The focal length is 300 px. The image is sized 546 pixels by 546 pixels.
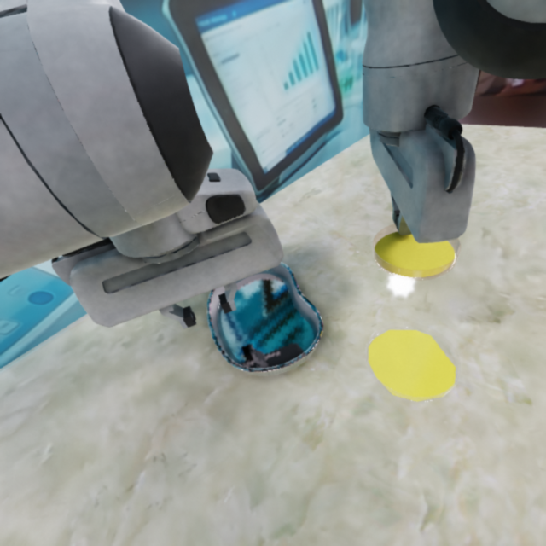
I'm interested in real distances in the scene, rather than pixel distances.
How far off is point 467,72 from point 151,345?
1.395 ft

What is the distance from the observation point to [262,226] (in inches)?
10.97

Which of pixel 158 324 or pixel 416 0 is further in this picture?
pixel 158 324

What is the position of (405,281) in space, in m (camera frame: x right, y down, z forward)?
(0.173, 0.011, 0.394)

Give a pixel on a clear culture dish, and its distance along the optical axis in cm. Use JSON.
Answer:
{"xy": [422, 273], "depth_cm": 28.8}

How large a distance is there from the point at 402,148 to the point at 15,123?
257mm

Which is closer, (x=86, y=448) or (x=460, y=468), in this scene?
(x=460, y=468)

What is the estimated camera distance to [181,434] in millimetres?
300

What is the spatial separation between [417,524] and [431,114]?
29.8 cm

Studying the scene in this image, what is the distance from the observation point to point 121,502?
0.870 ft

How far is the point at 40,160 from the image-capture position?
10.9 centimetres

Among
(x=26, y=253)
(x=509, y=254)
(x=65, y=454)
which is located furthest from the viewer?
(x=509, y=254)

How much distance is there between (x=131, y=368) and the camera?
0.374 m

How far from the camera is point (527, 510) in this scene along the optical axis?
211 millimetres

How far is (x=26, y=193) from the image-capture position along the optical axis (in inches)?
4.46

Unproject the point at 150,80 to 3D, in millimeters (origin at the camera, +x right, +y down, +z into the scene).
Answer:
(-47, -74, 116)

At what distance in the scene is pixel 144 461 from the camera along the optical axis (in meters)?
0.287

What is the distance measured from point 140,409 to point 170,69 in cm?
32.7
